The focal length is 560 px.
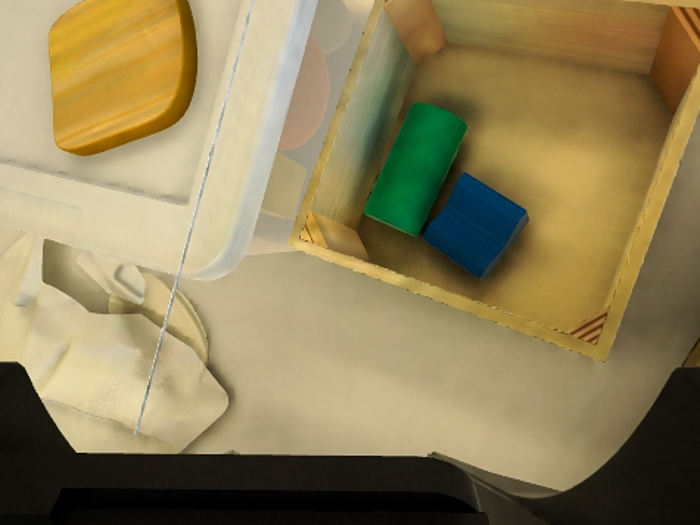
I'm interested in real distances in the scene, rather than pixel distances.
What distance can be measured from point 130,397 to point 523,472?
0.212 m

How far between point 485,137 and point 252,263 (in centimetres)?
14.4

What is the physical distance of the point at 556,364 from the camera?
0.844 ft

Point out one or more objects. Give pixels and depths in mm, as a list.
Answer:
- green cylinder block [428, 146]: 257 mm
- small blue block [475, 216]: 256 mm
- wooden block [111, 95]: 209 mm

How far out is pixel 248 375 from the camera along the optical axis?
31.3 centimetres

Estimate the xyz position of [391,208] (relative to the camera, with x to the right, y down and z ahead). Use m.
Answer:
(0.019, -0.025, 0.259)

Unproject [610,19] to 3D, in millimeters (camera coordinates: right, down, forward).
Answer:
(101, -94, 220)

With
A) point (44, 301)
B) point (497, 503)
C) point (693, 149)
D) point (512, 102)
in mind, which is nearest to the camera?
point (497, 503)

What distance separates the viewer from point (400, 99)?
28.9cm

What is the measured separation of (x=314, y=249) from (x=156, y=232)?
0.224 feet

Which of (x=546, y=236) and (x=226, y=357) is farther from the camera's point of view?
(x=226, y=357)

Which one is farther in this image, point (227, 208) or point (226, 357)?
point (226, 357)

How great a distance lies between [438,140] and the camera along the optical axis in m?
0.257

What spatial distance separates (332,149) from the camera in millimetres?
242

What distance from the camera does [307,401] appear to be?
0.979 feet

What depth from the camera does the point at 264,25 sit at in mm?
189

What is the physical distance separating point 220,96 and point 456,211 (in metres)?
0.122

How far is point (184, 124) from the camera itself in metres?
0.204
